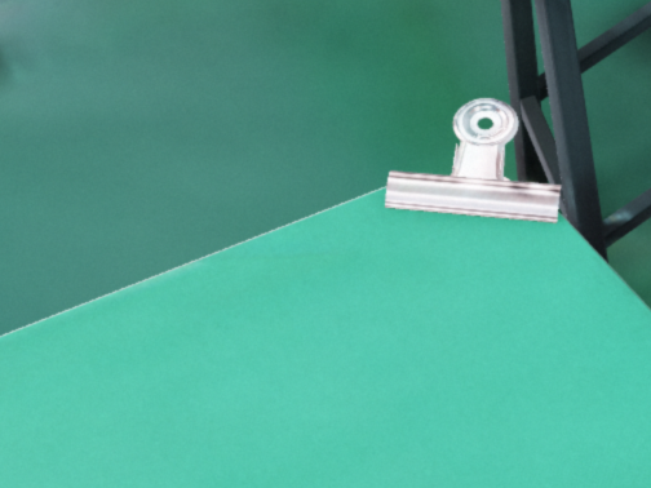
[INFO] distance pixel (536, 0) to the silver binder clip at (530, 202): 0.78 meters
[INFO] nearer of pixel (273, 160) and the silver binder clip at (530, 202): The silver binder clip at (530, 202)
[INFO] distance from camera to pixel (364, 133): 1.72 meters
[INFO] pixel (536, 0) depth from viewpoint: 1.37 meters
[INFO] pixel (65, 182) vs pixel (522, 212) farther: Pixel (65, 182)
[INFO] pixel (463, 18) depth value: 1.86 meters
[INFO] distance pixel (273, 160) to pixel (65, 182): 0.24 meters
